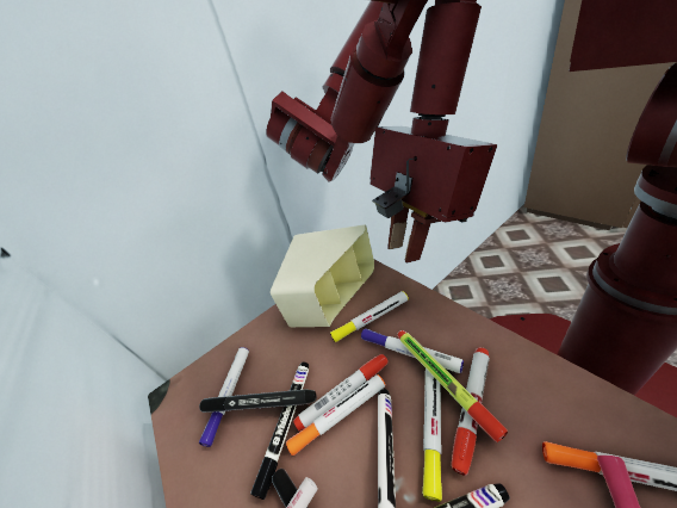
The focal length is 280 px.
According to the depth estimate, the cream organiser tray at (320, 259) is 423 mm from the camera.
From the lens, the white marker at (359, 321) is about 408 mm away.
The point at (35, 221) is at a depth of 427 mm.
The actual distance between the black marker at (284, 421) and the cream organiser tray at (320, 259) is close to 218 mm.
